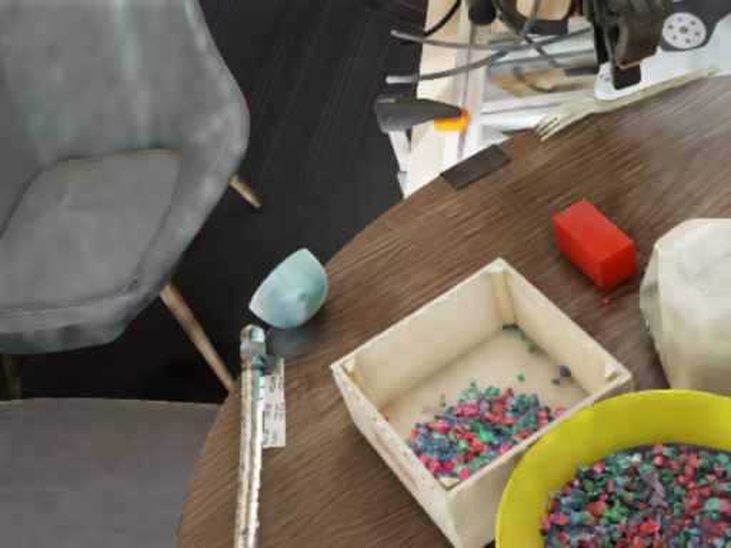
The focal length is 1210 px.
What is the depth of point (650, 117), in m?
0.927
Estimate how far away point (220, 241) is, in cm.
252.4
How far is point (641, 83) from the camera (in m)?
1.204
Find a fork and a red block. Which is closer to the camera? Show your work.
Fork: at (588, 103), depth ≈ 93.6 cm
Red block: at (597, 237), depth ≈ 81.4 cm
Depths: 81.4 < 93.6
Answer: red block
